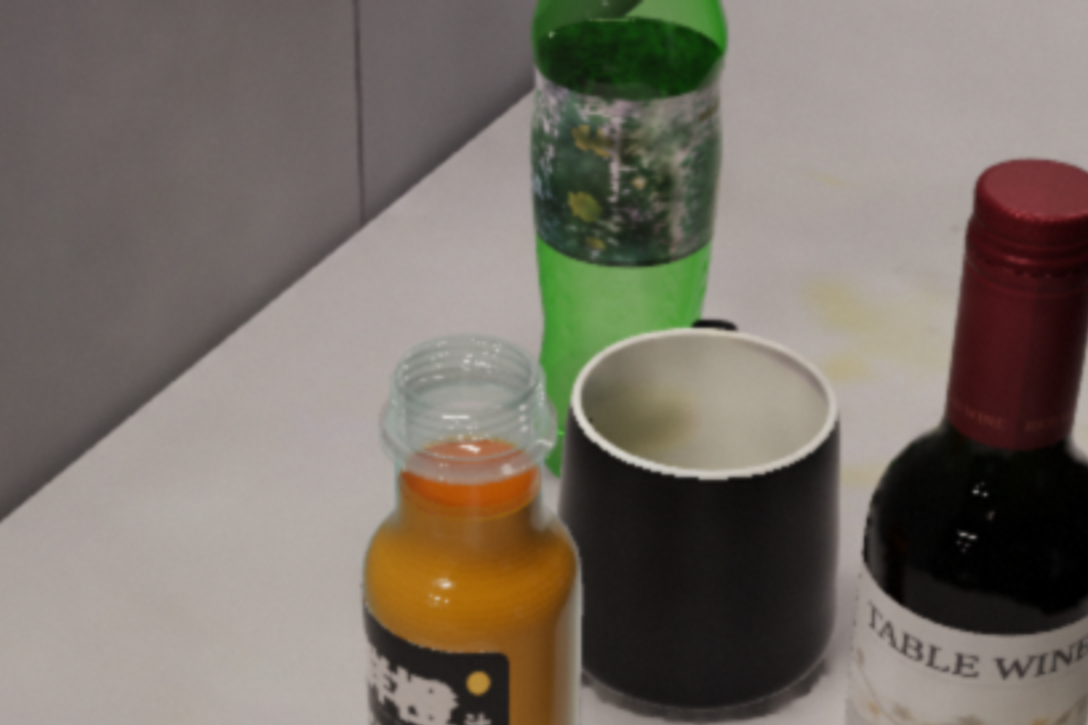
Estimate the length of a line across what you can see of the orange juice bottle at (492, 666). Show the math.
Physical size ≈ 5.3 cm
Endpoints: (366, 666), (580, 666)
Apparent size = 580 - 366 = 214 px
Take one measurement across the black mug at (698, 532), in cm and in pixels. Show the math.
Physical size ≈ 12.4 cm
Endpoints: (698, 319), (698, 711)
Apparent size = 711 - 319 = 392 px
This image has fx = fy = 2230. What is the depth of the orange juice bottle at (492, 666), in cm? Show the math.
Depth = focal length · physical size / apparent size = 2230 · 5.3 / 214 = 55.2 cm
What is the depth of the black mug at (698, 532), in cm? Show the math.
Depth = focal length · physical size / apparent size = 2230 · 12.4 / 392 = 70.5 cm
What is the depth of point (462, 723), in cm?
54.1
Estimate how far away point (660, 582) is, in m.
0.666
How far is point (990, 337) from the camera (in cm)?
49.2
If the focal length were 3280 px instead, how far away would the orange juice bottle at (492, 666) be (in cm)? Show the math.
Depth = focal length · physical size / apparent size = 3280 · 5.3 / 214 = 81.2 cm
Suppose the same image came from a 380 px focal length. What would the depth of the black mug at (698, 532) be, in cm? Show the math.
Depth = focal length · physical size / apparent size = 380 · 12.4 / 392 = 12.0 cm
